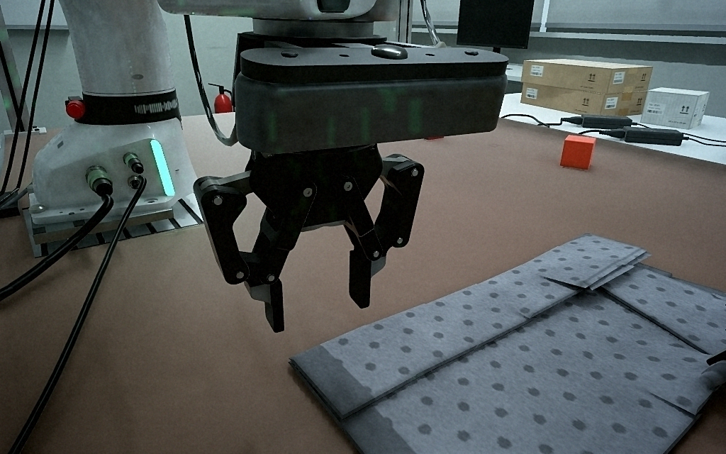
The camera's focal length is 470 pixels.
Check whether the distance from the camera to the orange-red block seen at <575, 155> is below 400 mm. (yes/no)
No.
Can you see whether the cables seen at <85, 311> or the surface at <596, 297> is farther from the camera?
The surface at <596, 297>.
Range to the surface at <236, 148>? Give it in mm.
1001 mm.
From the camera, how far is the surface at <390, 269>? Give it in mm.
521 mm.
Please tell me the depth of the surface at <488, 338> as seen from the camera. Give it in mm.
395 mm.
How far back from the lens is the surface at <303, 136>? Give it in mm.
173 mm.
